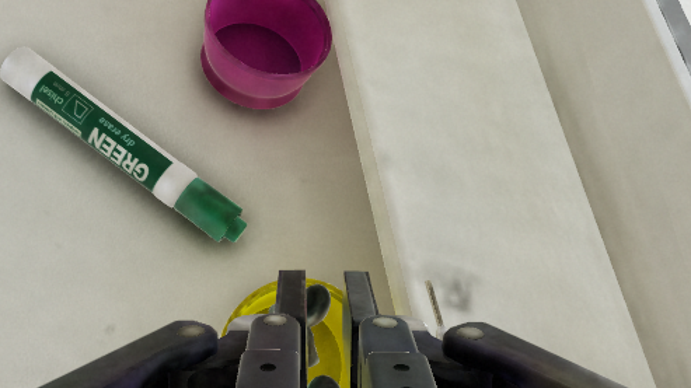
### depth of the spot at pixel 327,72 relative to the green marker at 145,163, how much more
[A] 2.0 centimeters [B] 1.0 centimeters [C] 7.9 centimeters [D] 4.0 centimeters
[C] 7.9 centimeters

### Which one's further back, the purple cup at 254,48 or the spot at pixel 365,31?
[A] the purple cup at 254,48 [B] the spot at pixel 365,31
[A] the purple cup at 254,48

### What's the camera depth reading for the spot at pixel 300,181?
[A] 50.6 centimeters [B] 76.3 centimeters [C] 33.5 centimeters
[C] 33.5 centimeters

### In the actual world, the spot at pixel 460,135 is how far from the spot at pixel 300,181?
[A] 5.0 centimeters [B] 8.7 centimeters
[B] 8.7 centimeters

